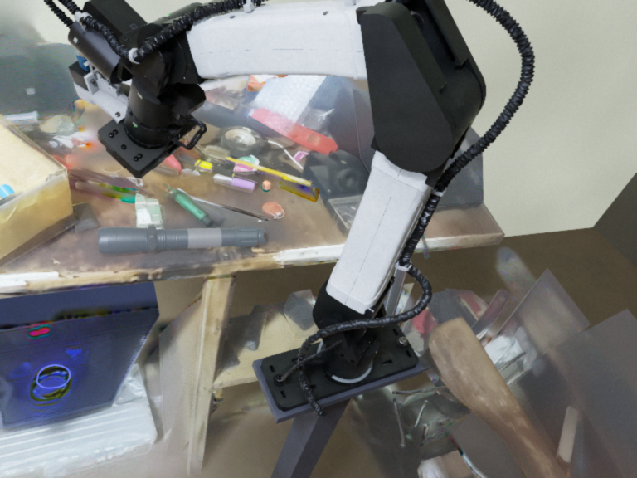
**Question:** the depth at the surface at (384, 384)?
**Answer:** 734 millimeters

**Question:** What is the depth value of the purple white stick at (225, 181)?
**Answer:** 928 millimeters

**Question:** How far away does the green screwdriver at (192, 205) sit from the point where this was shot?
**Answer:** 868 millimeters

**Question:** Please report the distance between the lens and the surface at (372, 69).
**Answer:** 423 millimeters

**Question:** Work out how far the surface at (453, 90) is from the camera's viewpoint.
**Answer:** 441 millimeters

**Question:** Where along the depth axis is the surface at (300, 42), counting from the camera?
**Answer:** 466 millimeters

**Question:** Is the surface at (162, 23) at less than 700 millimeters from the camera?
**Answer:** Yes

